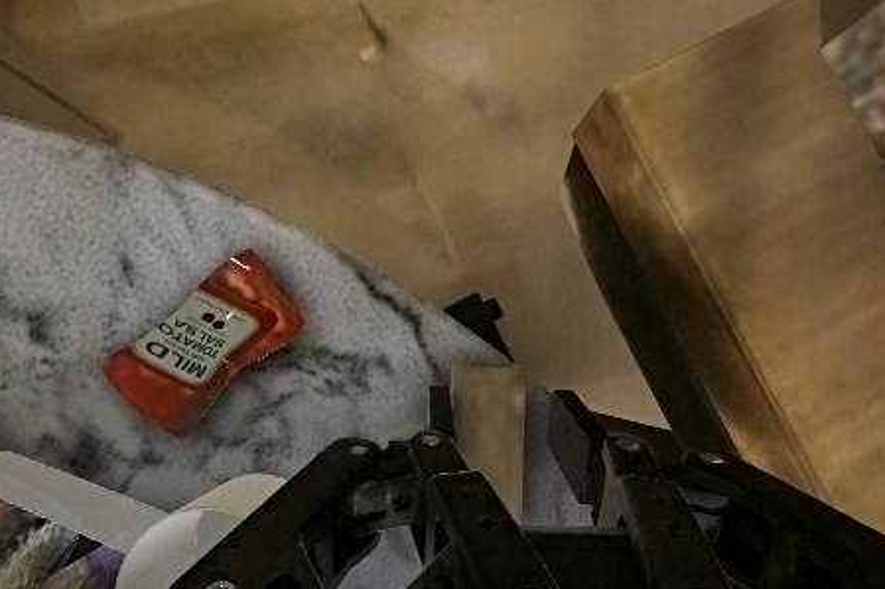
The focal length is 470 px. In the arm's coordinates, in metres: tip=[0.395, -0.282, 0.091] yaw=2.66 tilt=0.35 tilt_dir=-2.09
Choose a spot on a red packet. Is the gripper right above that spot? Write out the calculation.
Red packet: at (205, 355)
Spot straight below the gripper: (491, 408)
Offset right in the image ≈ -0.105 m
Offset up in the image ≈ 0.016 m
Image right, in the arm's axes = (cos(yaw), sin(yaw)) = (cos(2.66), sin(2.66)) = (-0.886, 0.463)
Image up, in the arm's axes = (-sin(yaw), cos(yaw)) = (-0.463, -0.886)
Move = offset right * image right + offset up * image up = -0.105 * (-0.886, 0.463) + 0.016 * (-0.463, -0.886) = (0.086, -0.063) m
New position = tip + move = (0.395, -0.282) + (0.086, -0.063) = (0.481, -0.345) m
Length of the move = sqrt(0.086^2 + (-0.063)^2) = 0.107 m
Lined up (within 0.02 m)? 0.107 >= 0.02, so no
